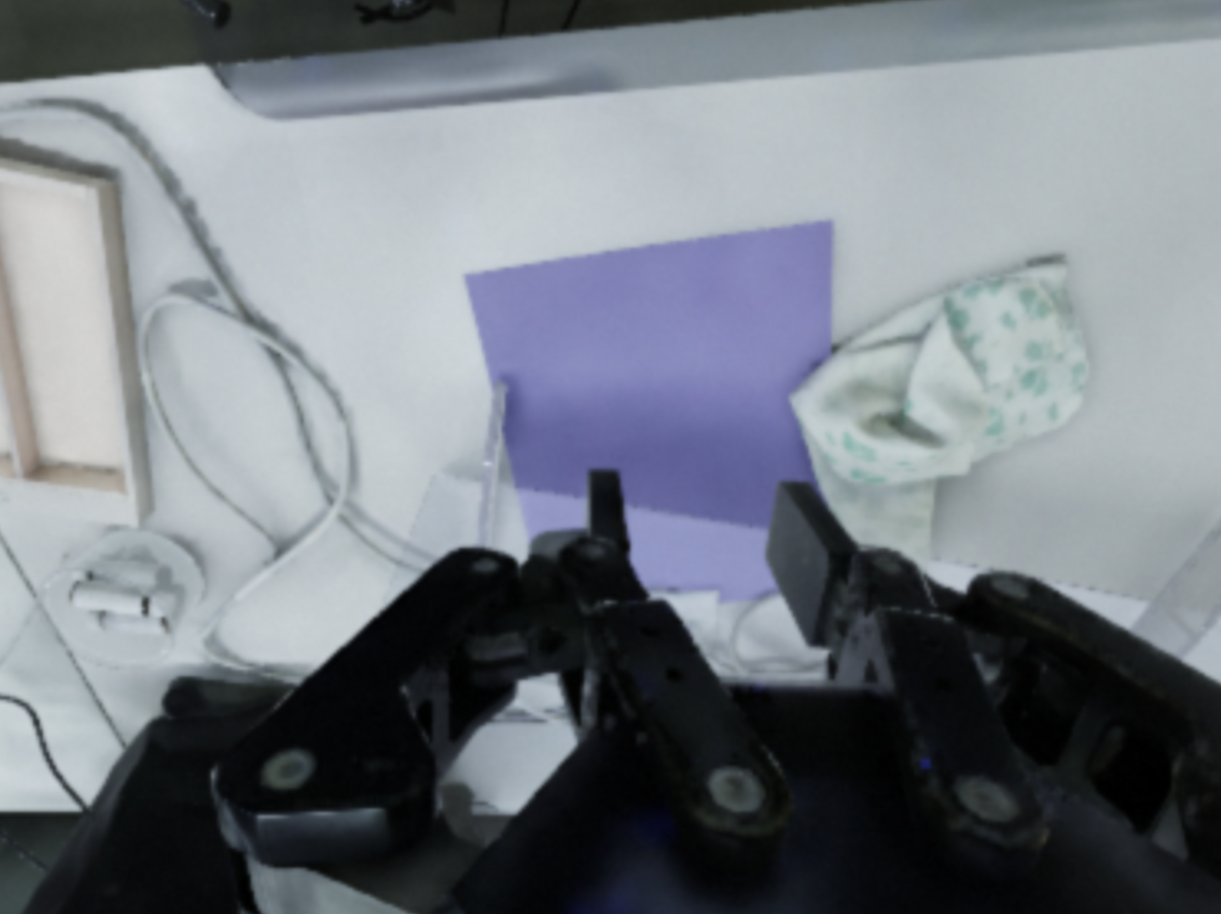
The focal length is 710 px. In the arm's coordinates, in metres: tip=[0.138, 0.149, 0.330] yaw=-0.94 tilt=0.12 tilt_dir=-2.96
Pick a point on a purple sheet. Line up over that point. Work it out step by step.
Purple sheet: pixel (727, 354)
Spot straight below the gripper: (643, 222)
Offset right in the picture: about 0.073 m
Offset up in the picture: about -0.090 m
Picture right, in the arm's axes = (cos(yaw), sin(yaw)) = (cos(-0.94), sin(-0.94)) = (0.590, -0.808)
Picture up, in the arm's axes = (-sin(yaw), cos(yaw)) = (0.808, 0.590)
Move = offset right * picture right + offset up * picture up = 0.073 * (0.590, -0.808) + (-0.090) * (0.808, 0.590) = (-0.030, -0.112) m
Target = tip + move = (0.138, 0.149) + (-0.030, -0.112) = (0.108, 0.037) m
Length of the move = sqrt((-0.030)^2 + (-0.112)^2) = 0.116 m
Lined up already (within 0.02 m)? 0.116 >= 0.02, so no
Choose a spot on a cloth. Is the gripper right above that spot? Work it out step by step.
Cloth: pixel (919, 424)
Spot straight below the gripper: (643, 222)
Offset right in the picture: about 0.207 m
Offset up in the picture: about -0.115 m
Picture right, in the arm's axes = (cos(yaw), sin(yaw)) = (cos(-0.94), sin(-0.94)) = (0.590, -0.808)
Picture up, in the arm's axes = (-sin(yaw), cos(yaw)) = (0.808, 0.590)
Move = offset right * picture right + offset up * picture up = 0.207 * (0.590, -0.808) + (-0.115) * (0.808, 0.590) = (0.029, -0.235) m
Target = tip + move = (0.138, 0.149) + (0.029, -0.235) = (0.167, -0.086) m
Length of the move = sqrt(0.029^2 + (-0.235)^2) = 0.237 m
Lined up (within 0.02 m)? 0.237 >= 0.02, so no
